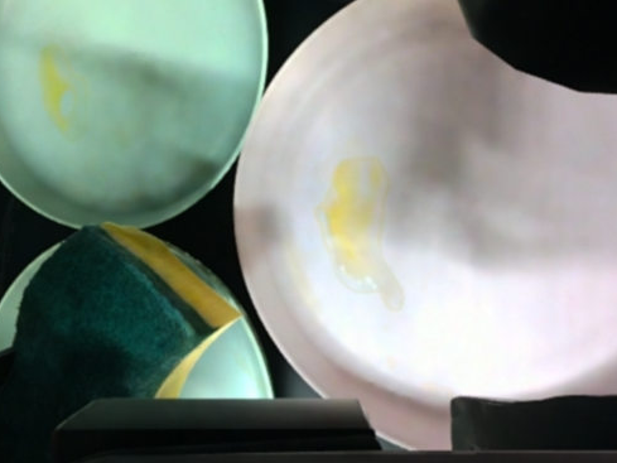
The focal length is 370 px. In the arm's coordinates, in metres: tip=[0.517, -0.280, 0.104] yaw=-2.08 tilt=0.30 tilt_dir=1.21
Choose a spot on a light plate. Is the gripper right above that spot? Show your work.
Light plate: pixel (139, 117)
Where the gripper would land: (398, 342)
Error right in the picture ≈ -0.139 m
Error up in the picture ≈ 0.113 m
Picture right, in the arm's axes = (cos(yaw), sin(yaw)) = (cos(-2.08), sin(-2.08)) = (-0.487, -0.873)
Picture up, in the arm's axes = (-sin(yaw), cos(yaw)) = (0.873, -0.487)
Move = error right * picture right + error up * picture up = -0.139 * (-0.487, -0.873) + 0.113 * (0.873, -0.487) = (0.166, 0.066) m
Target = tip + move = (0.517, -0.280) + (0.166, 0.066) = (0.683, -0.214) m
Length of the move = sqrt(0.166^2 + 0.066^2) = 0.179 m
Lined up (within 0.02 m)? 0.179 >= 0.02, so no
